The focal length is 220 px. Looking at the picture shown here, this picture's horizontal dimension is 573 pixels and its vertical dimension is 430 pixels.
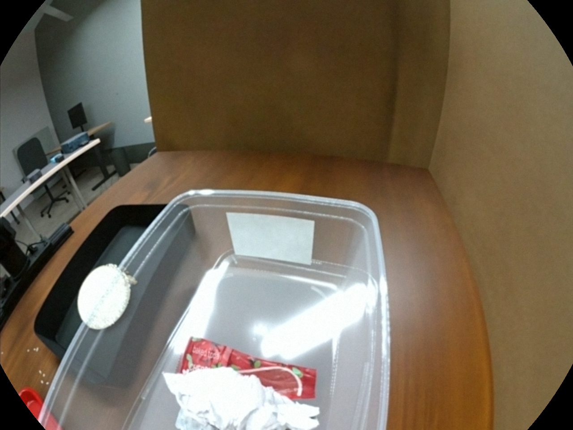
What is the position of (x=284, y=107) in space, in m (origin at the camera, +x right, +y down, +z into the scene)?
(-0.006, -0.242, 0.461)

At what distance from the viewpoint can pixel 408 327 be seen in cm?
18.6

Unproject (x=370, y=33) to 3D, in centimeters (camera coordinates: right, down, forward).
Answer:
(16.4, -35.2, 30.9)

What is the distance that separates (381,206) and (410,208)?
53 millimetres

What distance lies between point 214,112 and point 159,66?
23.7cm

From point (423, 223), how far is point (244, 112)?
45.1cm

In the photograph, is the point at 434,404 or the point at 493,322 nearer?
the point at 434,404

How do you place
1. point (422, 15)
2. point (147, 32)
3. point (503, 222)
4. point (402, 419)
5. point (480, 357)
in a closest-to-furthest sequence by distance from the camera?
point (402, 419) → point (480, 357) → point (503, 222) → point (422, 15) → point (147, 32)

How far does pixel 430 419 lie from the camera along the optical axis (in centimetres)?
10.6

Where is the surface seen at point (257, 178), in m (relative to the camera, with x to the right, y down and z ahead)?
(-0.058, -0.073, 0.437)

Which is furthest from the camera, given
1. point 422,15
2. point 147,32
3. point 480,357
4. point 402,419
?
point 147,32

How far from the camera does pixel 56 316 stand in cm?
16.8

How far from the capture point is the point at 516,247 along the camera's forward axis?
0.142m

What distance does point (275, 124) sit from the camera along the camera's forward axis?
49.3 centimetres

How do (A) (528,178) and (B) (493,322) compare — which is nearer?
(A) (528,178)

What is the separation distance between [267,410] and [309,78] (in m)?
0.512

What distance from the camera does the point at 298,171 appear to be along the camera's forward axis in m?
0.450

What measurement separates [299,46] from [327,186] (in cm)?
29.8

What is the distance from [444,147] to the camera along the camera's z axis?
0.353 metres

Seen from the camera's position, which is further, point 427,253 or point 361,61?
point 361,61

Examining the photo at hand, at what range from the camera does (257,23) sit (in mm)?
348

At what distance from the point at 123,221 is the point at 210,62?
1.336ft

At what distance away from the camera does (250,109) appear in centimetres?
48.5
